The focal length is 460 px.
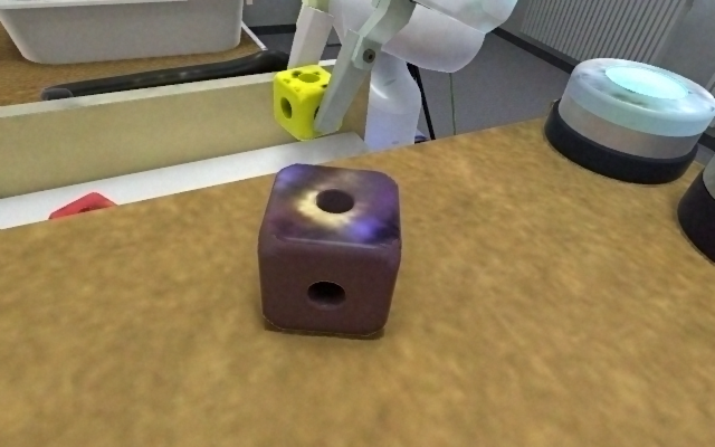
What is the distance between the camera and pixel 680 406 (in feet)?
0.41

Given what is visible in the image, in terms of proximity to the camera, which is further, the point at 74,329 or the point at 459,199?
the point at 459,199

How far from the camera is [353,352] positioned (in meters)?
0.13

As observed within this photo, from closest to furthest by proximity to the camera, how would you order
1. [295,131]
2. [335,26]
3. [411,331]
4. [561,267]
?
1. [411,331]
2. [561,267]
3. [295,131]
4. [335,26]

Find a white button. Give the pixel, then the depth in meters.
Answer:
(649, 112), 0.192 meters

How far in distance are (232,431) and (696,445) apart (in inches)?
4.61

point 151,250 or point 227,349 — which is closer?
point 227,349

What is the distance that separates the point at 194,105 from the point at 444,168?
238 millimetres

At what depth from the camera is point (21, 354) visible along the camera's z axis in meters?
0.12

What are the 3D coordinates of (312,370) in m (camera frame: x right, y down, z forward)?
(-0.012, 0.039, 0.122)

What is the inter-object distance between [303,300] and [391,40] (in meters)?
0.54

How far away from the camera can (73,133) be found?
33.1 cm

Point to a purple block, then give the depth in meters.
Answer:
(341, 269), 0.112 meters

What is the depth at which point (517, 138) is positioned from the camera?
0.769 ft

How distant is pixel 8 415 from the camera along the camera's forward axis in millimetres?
106

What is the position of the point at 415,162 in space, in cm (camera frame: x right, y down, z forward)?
(2.6, -2.8, 20.7)

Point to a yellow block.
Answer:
(298, 121)

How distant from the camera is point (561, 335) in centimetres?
13.9

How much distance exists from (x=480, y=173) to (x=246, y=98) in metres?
0.24

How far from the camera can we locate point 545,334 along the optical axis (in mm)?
139
